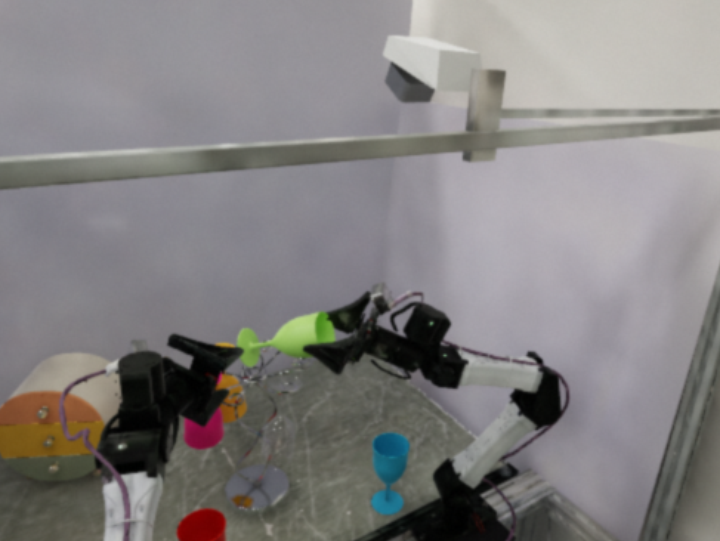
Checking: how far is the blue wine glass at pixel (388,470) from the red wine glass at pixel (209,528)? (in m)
The vector from the blue wine glass at pixel (388,470) to the red wine glass at pixel (209,528) has a length of 0.38 meters.
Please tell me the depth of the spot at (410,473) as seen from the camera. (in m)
Along the camera's viewing axis, the spot at (410,473) is 1.38 meters out.
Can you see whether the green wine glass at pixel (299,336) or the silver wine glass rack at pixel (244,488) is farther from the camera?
Given the green wine glass at pixel (299,336) and the silver wine glass rack at pixel (244,488), the farther one from the lens is the silver wine glass rack.
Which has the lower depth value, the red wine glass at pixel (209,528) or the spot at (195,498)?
In this photo, of the red wine glass at pixel (209,528) and the spot at (195,498), the one closer to the camera is the red wine glass at pixel (209,528).
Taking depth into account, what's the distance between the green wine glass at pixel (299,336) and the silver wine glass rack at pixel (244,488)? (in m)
In the real scene, the green wine glass at pixel (299,336) and the silver wine glass rack at pixel (244,488) are separated by 0.51 meters, point to point.
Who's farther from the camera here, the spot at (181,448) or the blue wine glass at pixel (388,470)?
Given the spot at (181,448) and the blue wine glass at pixel (388,470), the farther one from the lens is the spot at (181,448).
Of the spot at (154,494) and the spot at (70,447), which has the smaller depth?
In the comparison between the spot at (154,494) and the spot at (70,447), the closer to the camera is the spot at (154,494).
